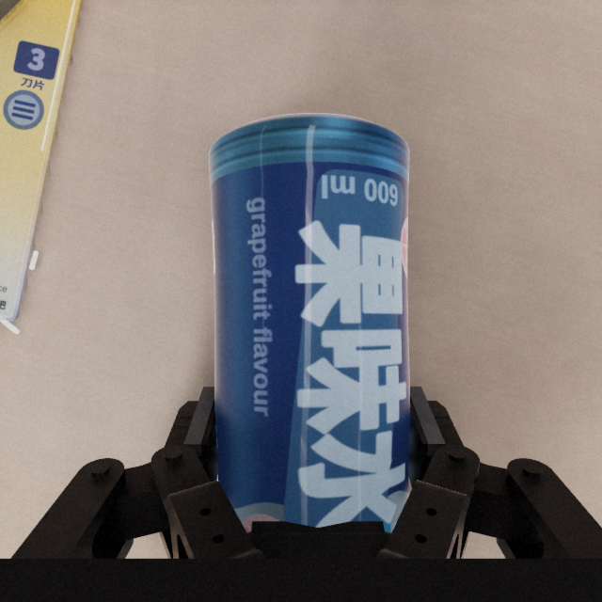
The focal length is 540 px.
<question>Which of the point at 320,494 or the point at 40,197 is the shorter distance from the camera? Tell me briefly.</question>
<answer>The point at 320,494, I think.</answer>
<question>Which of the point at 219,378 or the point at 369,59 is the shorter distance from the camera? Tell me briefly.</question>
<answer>The point at 219,378, I think.</answer>
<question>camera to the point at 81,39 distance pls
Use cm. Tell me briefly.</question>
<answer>Around 22.1 centimeters.</answer>
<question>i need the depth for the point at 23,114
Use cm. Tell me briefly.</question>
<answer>21.7 centimeters from the camera.</answer>
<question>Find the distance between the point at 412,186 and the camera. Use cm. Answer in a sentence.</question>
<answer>The depth is 22.8 centimeters.</answer>
